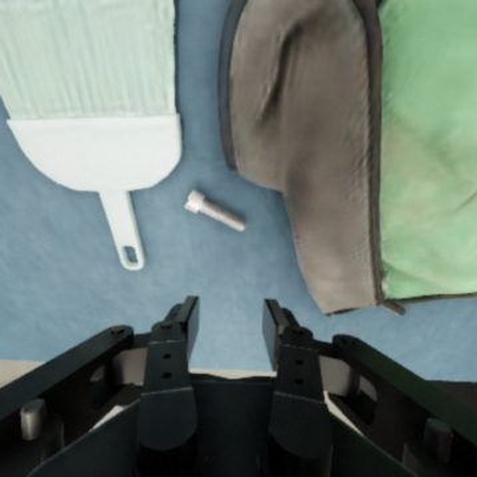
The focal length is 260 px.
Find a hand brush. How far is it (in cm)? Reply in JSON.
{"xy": [92, 68], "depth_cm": 15.5}
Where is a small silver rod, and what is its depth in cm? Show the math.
Position in the image: (227, 217)
Edge pixels: (188, 197), (244, 226)
Apparent size = √((244 - 188)² + (226 - 197)²) = 63 px
Actual size ≈ 4.9 cm
Depth = focal length × actual size / apparent size = 260 × 4.9 / 63 = 20.2 cm
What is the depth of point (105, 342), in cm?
9.4
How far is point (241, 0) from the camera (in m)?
0.131
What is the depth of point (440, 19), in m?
0.127
